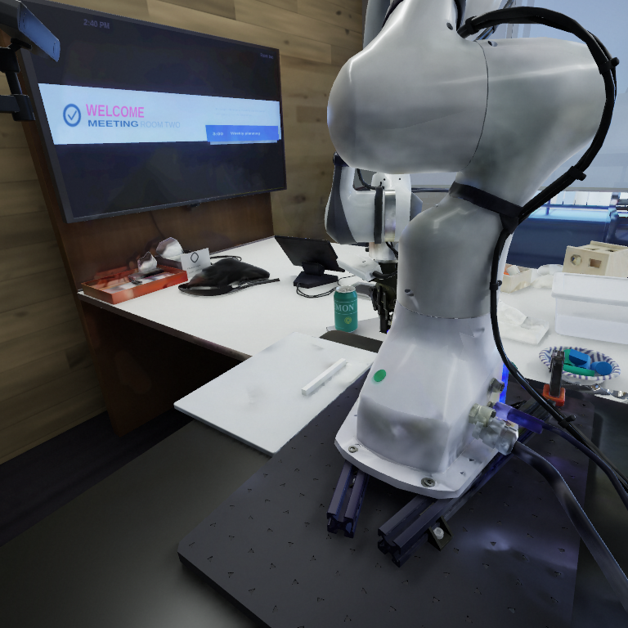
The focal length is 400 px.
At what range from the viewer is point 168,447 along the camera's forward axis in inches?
20.64

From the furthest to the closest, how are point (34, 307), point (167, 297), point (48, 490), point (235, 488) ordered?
point (34, 307), point (48, 490), point (167, 297), point (235, 488)

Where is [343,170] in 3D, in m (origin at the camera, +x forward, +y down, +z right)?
(0.712, -0.255, 0.053)

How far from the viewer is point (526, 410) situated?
496 mm

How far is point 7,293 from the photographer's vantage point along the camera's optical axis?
1706mm

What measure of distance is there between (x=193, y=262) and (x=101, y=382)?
703 millimetres

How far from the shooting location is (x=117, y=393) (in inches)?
74.26

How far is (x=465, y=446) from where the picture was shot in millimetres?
420

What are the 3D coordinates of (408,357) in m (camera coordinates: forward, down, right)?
(0.421, 0.046, 0.099)

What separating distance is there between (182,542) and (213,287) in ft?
4.30

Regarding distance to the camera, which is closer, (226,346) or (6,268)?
(226,346)

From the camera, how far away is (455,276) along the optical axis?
39.0cm

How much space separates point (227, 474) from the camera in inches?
18.70

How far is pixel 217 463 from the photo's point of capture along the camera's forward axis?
0.49 meters

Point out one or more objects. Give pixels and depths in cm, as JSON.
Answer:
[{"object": "black bag", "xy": [233, 269], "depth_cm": 166.7}, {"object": "red tray", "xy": [117, 280], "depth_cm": 171.5}, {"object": "translucent storage box", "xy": [602, 323], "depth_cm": 101.0}, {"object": "touch panel", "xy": [312, 262], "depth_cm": 156.7}]

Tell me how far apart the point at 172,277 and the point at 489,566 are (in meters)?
1.54

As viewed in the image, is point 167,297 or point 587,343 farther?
point 167,297

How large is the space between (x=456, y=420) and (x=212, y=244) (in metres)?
1.94
